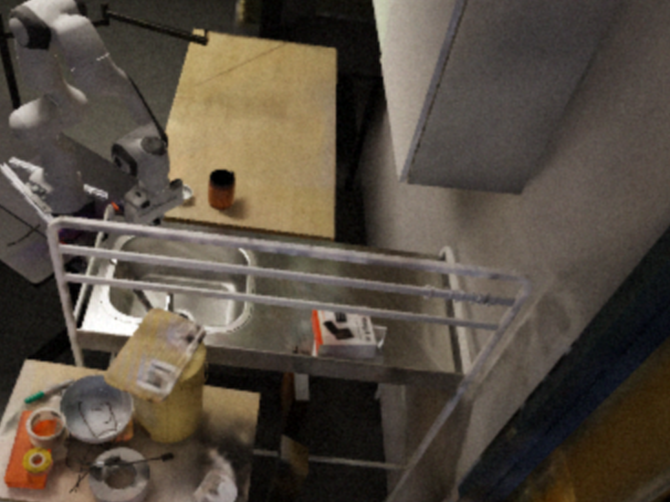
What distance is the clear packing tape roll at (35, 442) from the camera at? 1.56 m
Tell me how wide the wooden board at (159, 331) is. 0.15 m
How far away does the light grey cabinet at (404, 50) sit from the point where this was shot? 1.70 m
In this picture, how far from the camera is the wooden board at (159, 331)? 1.50 m
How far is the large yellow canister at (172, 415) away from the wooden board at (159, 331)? 0.21 m
